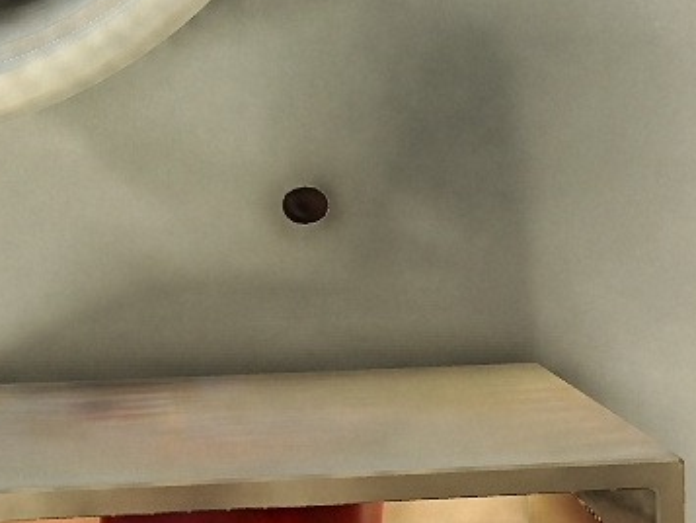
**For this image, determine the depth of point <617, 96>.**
197 millimetres

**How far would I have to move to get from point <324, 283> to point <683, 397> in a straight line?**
86 millimetres

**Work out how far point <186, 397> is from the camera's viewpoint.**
174 millimetres

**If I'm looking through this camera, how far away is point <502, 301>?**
199 millimetres

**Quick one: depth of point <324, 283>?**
193 millimetres

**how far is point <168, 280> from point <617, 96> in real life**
106 millimetres

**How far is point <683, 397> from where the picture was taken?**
207 millimetres

